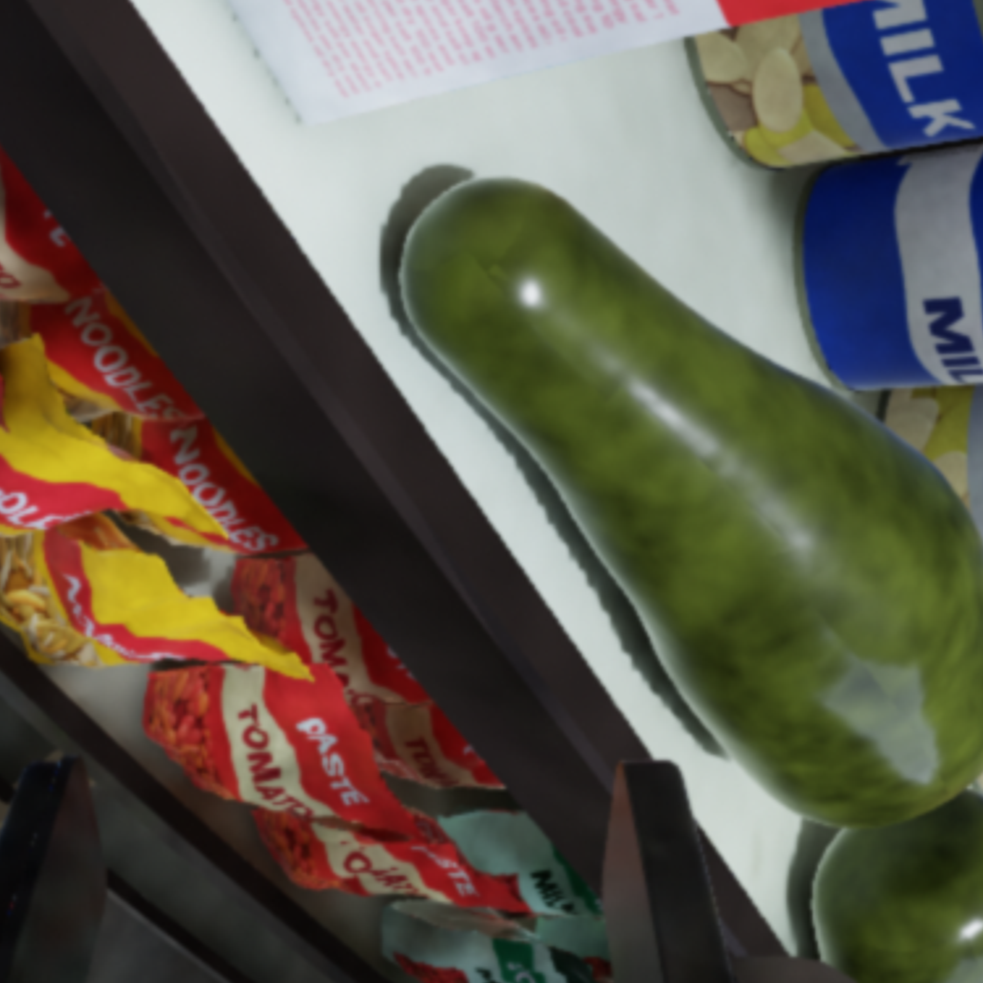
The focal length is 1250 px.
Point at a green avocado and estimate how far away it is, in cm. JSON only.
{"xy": [829, 517], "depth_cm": 21.5}
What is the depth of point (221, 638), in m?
0.44
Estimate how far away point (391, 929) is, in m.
0.61
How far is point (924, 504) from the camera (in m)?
0.23
